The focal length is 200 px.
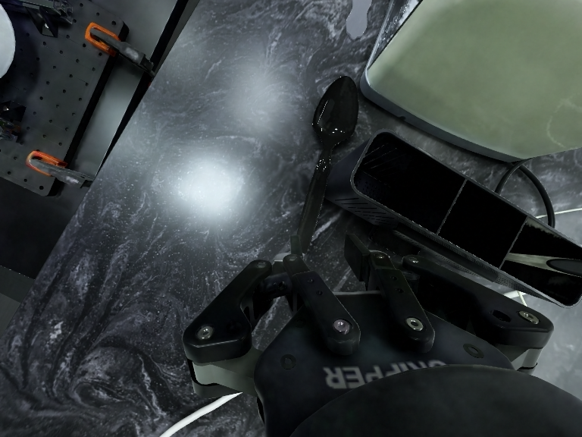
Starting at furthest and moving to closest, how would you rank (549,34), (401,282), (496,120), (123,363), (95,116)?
(95,116), (123,363), (496,120), (549,34), (401,282)

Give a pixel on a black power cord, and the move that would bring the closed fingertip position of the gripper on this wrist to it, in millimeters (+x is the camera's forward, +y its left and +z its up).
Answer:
(547, 200), offset (125, -352, 48)

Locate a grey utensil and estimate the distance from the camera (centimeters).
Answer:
[358, 7], 25.5 centimeters

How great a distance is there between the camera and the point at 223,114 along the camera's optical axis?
0.262m

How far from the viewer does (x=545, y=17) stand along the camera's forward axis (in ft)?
0.428

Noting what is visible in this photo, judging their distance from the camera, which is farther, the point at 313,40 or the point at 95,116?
the point at 95,116

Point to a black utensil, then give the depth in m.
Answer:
[337, 114], 0.262 m

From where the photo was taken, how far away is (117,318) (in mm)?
275

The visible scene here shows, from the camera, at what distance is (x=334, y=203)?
0.283 metres

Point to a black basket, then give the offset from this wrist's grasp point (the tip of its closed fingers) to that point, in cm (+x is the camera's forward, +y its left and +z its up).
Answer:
[392, 181], offset (8.7, -10.5, 6.9)

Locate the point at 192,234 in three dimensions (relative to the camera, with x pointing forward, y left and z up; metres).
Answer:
(0.273, 0.134, -0.021)

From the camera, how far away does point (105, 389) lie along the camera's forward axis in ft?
0.928

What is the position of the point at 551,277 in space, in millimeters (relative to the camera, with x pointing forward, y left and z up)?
(218, -283, -64)

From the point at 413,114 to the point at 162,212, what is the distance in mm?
348

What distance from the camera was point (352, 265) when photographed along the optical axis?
151 millimetres

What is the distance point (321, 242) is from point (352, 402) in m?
0.253

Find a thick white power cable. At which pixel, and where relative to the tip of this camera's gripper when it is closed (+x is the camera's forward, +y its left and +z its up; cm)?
[178, 425], offset (10.3, 17.9, -26.0)

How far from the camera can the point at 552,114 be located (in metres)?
0.186

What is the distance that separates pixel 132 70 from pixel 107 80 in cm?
4.2

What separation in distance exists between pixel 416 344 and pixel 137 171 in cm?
32.7

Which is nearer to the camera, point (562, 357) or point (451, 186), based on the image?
point (451, 186)

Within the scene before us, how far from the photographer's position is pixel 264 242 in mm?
281
